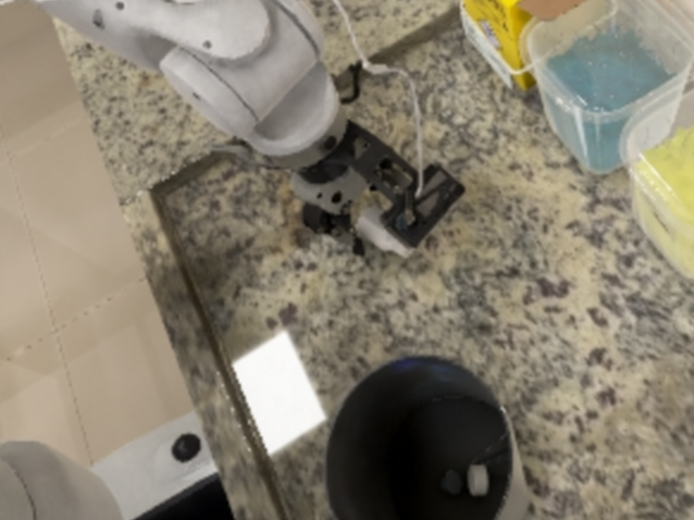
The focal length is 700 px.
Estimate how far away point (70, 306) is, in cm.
178.9
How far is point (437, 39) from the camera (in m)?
0.852
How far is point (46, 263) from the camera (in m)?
1.865
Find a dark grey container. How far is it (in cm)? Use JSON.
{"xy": [401, 430], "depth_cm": 64.0}
